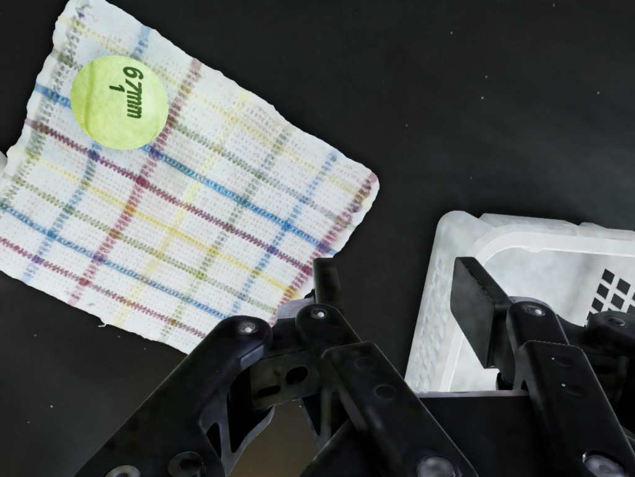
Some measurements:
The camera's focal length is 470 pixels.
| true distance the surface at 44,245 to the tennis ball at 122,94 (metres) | 0.18 |
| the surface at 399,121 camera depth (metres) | 0.41 |
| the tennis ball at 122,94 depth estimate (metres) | 0.32 |
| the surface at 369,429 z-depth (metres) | 0.08 |
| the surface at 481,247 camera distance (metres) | 0.33 |
